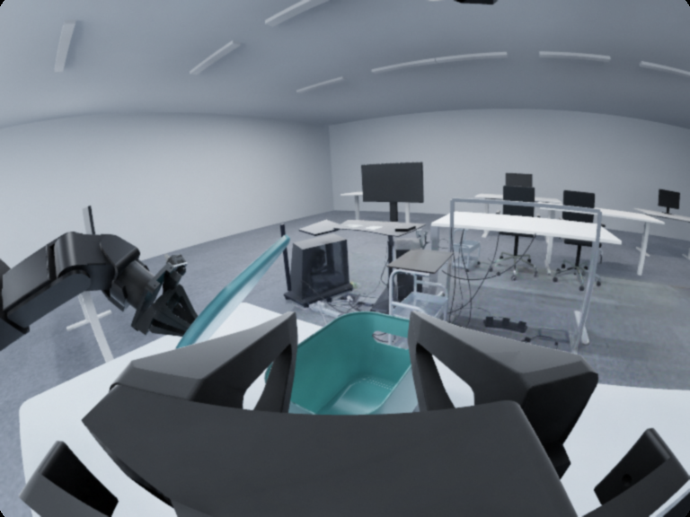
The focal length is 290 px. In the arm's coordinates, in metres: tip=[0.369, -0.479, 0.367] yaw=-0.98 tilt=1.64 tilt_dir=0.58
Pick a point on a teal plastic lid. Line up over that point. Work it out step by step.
Teal plastic lid: at (246, 280)
Going straight down, the gripper lands: below the picture
Error right in the picture: about -0.101 m
Error up in the picture: about 0.155 m
Picture right, in the arm's axes = (cos(yaw), sin(yaw)) = (cos(-0.98), sin(-0.98)) = (0.557, -0.830)
Picture up, in the arm's axes = (-sin(yaw), cos(yaw)) = (0.830, 0.557)
Move = error right * picture right + error up * picture up = -0.101 * (0.557, -0.830) + 0.155 * (0.830, 0.557) = (0.072, 0.170) m
New position = tip + move = (0.369, -0.479) + (0.072, 0.170) = (0.441, -0.309) m
Length of the move = sqrt(0.072^2 + 0.170^2) = 0.185 m
Already lined up (within 0.02 m)? 0.185 >= 0.02, so no
